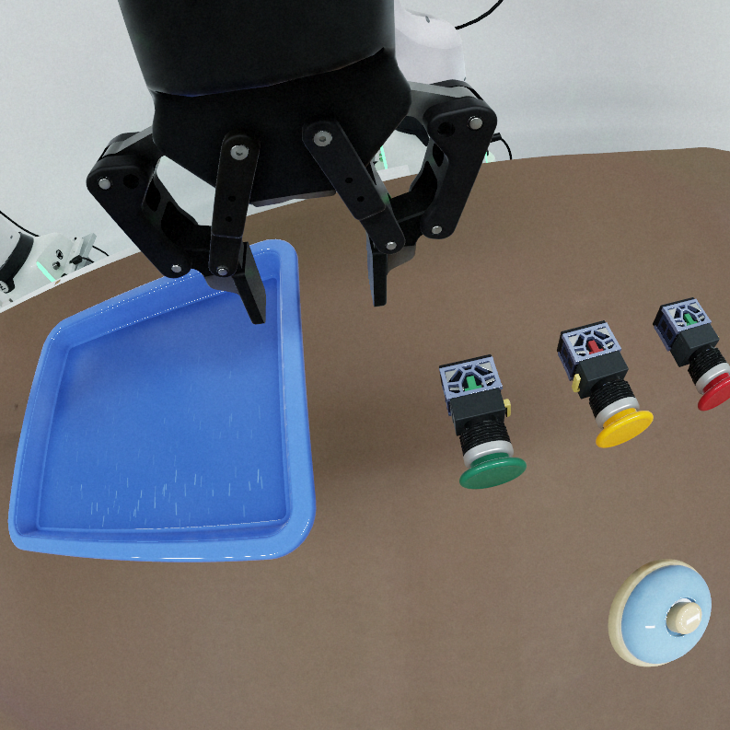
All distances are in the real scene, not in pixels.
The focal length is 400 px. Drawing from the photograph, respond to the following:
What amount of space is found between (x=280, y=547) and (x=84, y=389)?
28.7 cm

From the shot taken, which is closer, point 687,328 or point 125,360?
point 687,328

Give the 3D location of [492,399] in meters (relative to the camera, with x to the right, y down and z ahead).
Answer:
(0.075, 0.020, 0.230)

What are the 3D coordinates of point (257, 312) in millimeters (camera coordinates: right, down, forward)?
(-50, -24, 182)

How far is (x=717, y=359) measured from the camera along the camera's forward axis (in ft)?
0.636

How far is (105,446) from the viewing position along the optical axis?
30.8 cm

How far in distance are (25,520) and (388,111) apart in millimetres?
446

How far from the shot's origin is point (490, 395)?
23.1 centimetres

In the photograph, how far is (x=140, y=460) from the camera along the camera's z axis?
0.960 ft

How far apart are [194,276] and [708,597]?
18.13 inches

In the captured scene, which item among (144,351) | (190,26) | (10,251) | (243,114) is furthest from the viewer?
(10,251)

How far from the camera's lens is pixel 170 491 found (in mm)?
274

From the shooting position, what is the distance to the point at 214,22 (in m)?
0.056

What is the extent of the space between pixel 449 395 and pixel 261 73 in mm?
202

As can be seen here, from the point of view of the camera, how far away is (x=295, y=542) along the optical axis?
216 mm

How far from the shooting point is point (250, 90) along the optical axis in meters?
0.093

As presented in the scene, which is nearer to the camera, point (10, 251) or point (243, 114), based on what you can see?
point (243, 114)
